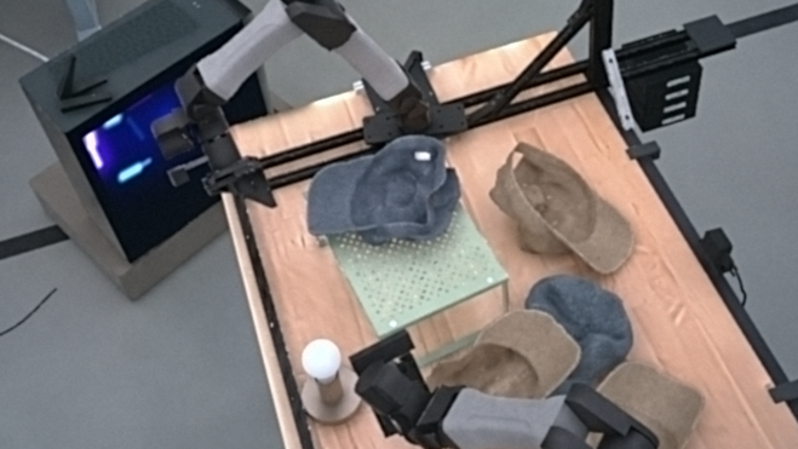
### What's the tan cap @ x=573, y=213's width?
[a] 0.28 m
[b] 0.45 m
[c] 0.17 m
[c]

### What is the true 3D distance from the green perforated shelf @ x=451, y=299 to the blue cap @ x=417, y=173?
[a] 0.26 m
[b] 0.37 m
[a]

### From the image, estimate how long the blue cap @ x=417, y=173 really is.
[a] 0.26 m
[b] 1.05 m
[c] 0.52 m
[a]

